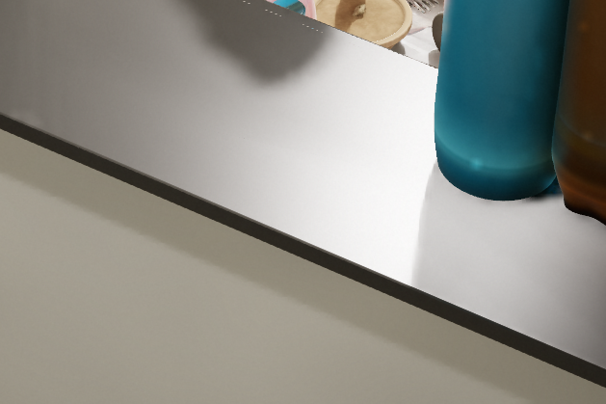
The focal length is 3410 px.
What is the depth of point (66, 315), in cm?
282.1
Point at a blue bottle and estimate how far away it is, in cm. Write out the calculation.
Position in the image: (487, 142)
Endpoints: (444, 5), (567, 19)
Span in the image = √((567 − 444)² + (19 − 5)²) = 124 px
Real span ≈ 9.2 cm
Distance = focal length × real span ÷ span in the image = 3410 × 9.2 ÷ 124 = 253.0 cm
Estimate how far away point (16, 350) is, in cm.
288.0
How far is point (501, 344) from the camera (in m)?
2.566
